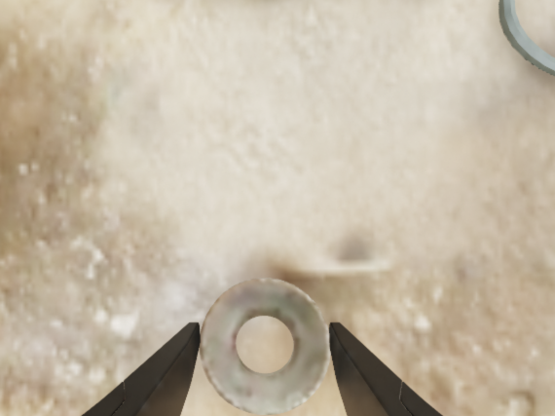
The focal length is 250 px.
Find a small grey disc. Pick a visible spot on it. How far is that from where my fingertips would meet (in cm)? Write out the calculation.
Where the fingertips would meet: at (261, 333), depth ≈ 10.7 cm
Small grey disc: at (215, 330), depth ≈ 10.7 cm
Ahead = object depth − fingertip depth = 10.7 − 10.7 = 0.0 cm
Right of the fingertips ≈ -2.0 cm
Down from the fingertips ≈ -0.1 cm
Straight-line distance = √(ahead² + right² + down²) = √(0.0² + (-2.0)² + (-0.1)²) = 2.0 cm
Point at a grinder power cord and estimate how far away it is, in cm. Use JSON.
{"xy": [516, 36], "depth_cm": 11.7}
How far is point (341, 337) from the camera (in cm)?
9.3
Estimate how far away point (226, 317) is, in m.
0.11
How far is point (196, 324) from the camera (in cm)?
10.2
